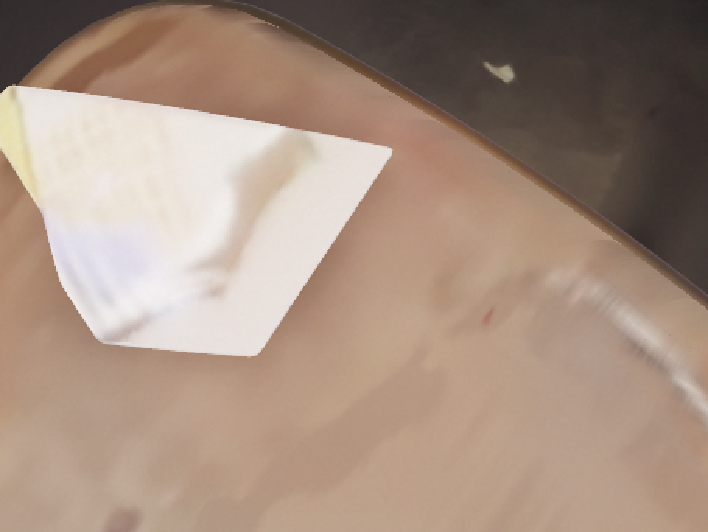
From where this photo was taken, how far away is the cream offcut at [175, 263] in cm?
11.0 centimetres
Quick check: how far is the spot at pixel [94, 150] from the cream offcut at [175, 263] in cm?
3.3 centimetres
depth from camera for the spot at pixel [182, 257]
(Unit: cm)
11.0 centimetres
